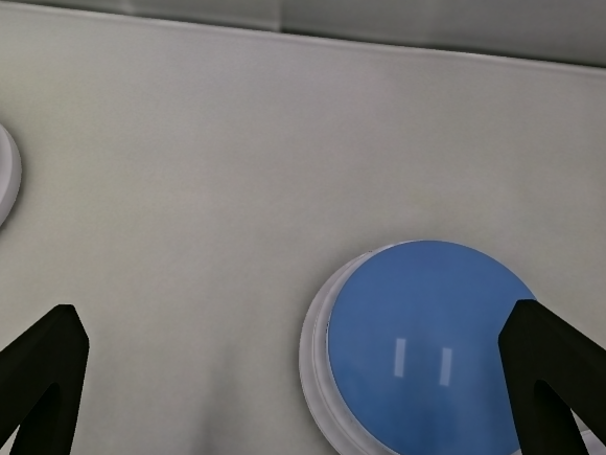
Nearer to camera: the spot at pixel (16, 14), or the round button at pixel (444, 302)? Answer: The round button at pixel (444, 302)
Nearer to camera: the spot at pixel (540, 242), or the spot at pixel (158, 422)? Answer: The spot at pixel (158, 422)
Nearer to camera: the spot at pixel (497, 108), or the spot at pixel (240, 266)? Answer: The spot at pixel (240, 266)
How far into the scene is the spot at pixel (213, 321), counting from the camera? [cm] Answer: 18.6 cm
